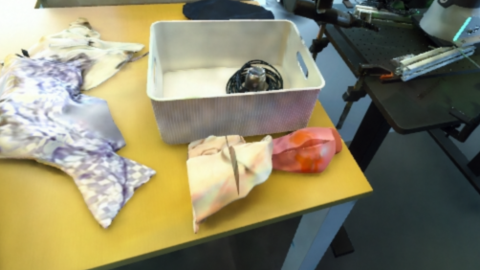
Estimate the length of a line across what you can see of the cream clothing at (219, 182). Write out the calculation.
Actual size ~ 14.8 cm
Opposite edges: (189, 186), (268, 177)
Size in pixels = sqrt((268 - 189)**2 + (186 - 177)**2) = 80 px
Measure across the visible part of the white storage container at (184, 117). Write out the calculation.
Actual size ~ 39.3 cm
Opposite edges: (147, 83), (323, 77)
Size in pixels = sqrt((323 - 147)**2 + (83 - 77)**2) = 176 px
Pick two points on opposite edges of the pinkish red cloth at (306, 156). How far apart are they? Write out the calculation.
Actual size ~ 10.5 cm
Opposite edges: (306, 127), (306, 173)
Size in pixels = 173 - 127 = 46 px
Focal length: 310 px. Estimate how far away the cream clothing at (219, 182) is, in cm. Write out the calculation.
Distance from the camera = focal length * actual size / size in pixels = 310 * 14.8 / 80 = 57.4 cm
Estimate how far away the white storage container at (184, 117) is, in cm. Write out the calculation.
Distance from the camera = focal length * actual size / size in pixels = 310 * 39.3 / 176 = 69.2 cm
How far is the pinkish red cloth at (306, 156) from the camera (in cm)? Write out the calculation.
Distance from the camera = focal length * actual size / size in pixels = 310 * 10.5 / 46 = 70.8 cm
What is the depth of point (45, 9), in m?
1.047
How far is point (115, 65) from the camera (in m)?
0.872
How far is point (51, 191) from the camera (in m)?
0.609
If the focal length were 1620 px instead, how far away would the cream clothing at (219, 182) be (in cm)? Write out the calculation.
Distance from the camera = focal length * actual size / size in pixels = 1620 * 14.8 / 80 = 299.7 cm
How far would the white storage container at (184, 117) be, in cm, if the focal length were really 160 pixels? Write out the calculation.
Distance from the camera = focal length * actual size / size in pixels = 160 * 39.3 / 176 = 35.7 cm
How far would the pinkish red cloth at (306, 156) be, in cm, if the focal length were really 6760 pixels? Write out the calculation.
Distance from the camera = focal length * actual size / size in pixels = 6760 * 10.5 / 46 = 1543.0 cm
